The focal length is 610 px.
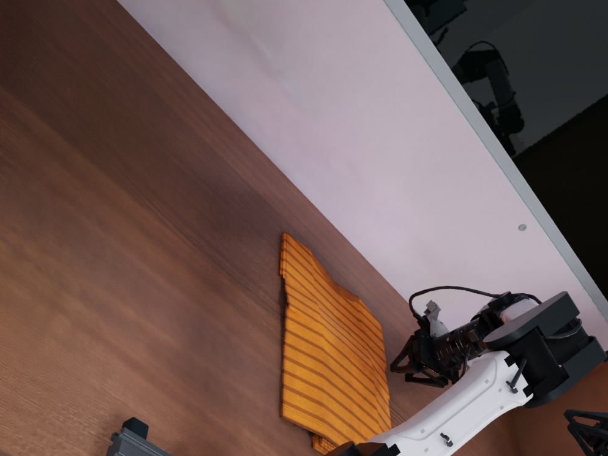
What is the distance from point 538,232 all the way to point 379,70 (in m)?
0.549

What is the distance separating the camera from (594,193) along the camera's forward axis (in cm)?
138.2

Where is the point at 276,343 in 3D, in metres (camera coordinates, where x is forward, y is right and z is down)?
(0.908, -0.041, 0.172)

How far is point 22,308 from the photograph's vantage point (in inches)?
22.44

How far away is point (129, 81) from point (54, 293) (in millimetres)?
451

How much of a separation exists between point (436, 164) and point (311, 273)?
371 mm

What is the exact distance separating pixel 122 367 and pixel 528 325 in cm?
46.3

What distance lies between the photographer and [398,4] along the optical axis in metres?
1.111

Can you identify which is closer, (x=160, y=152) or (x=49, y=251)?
(x=49, y=251)

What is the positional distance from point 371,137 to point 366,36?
0.208 meters

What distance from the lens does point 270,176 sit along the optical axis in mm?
1214

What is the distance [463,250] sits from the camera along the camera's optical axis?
55.63 inches

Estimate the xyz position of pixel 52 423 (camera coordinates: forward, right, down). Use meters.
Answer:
(0.533, -0.220, 0.171)

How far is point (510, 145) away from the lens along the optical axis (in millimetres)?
1305

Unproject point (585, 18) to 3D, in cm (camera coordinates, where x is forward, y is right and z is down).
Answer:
(113.9, 52.2, -38.9)

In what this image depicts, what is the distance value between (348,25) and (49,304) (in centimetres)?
73.4

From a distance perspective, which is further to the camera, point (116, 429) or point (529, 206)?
point (529, 206)

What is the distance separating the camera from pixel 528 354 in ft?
2.343

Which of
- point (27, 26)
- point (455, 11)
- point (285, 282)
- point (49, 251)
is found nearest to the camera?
point (49, 251)

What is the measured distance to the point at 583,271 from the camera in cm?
151.6

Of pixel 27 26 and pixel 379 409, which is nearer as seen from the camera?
pixel 27 26

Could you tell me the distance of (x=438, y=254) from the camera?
142.0cm

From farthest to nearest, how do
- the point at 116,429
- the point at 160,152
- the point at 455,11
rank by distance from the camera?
1. the point at 455,11
2. the point at 160,152
3. the point at 116,429
